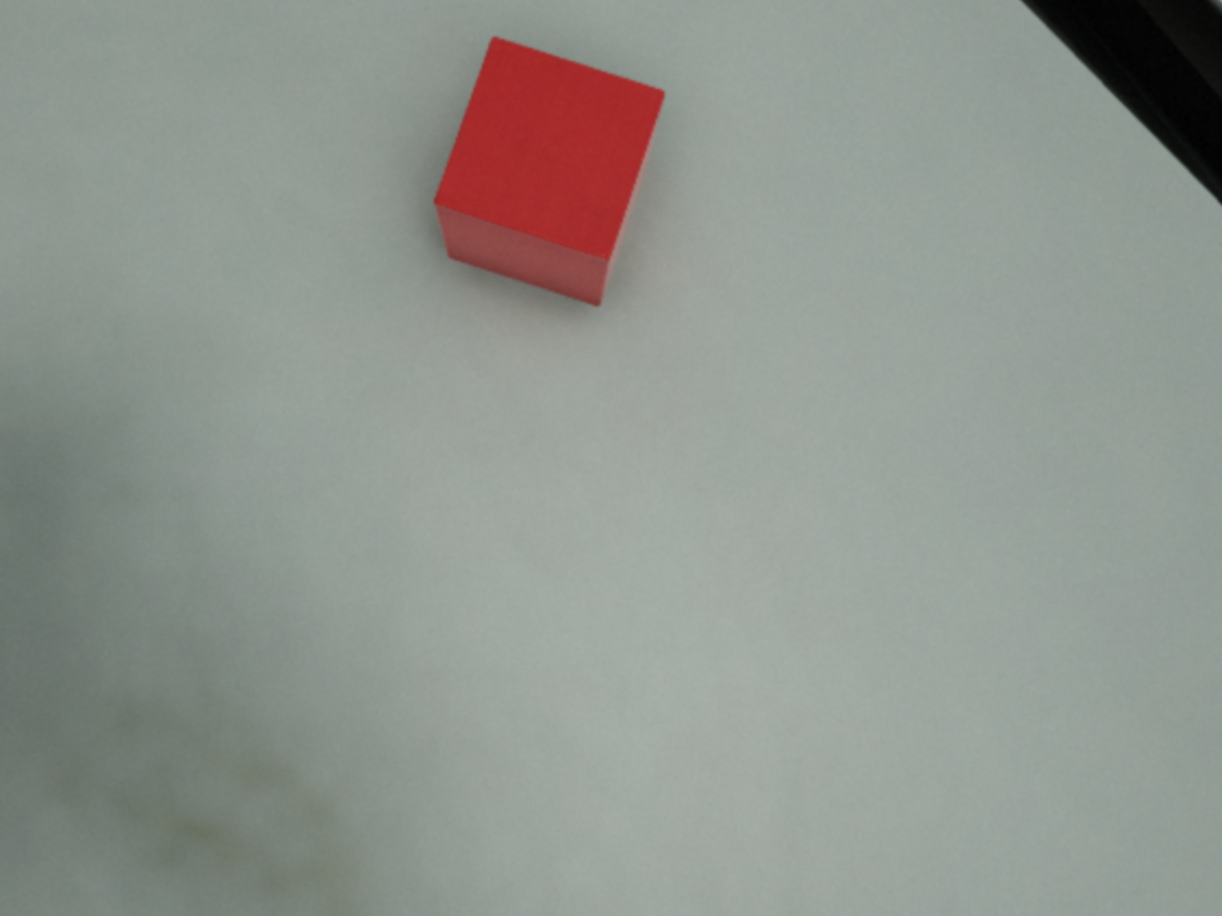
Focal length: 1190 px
Q: Give your best guess for how wide the red block at pixel (x=515, y=181) is. Answer in centimetres.
A: About 4.0 centimetres
